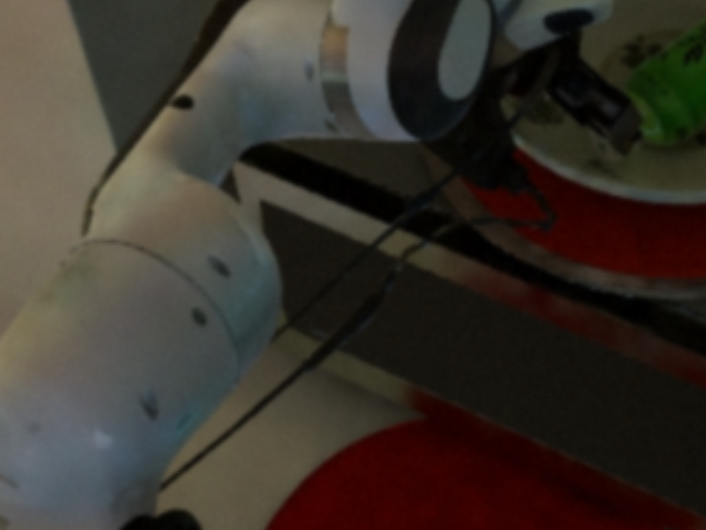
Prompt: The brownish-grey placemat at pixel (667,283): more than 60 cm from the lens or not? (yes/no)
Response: Yes.

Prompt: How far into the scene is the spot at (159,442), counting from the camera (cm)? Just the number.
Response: 92

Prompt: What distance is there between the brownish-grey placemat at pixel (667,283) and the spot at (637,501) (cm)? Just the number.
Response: 27

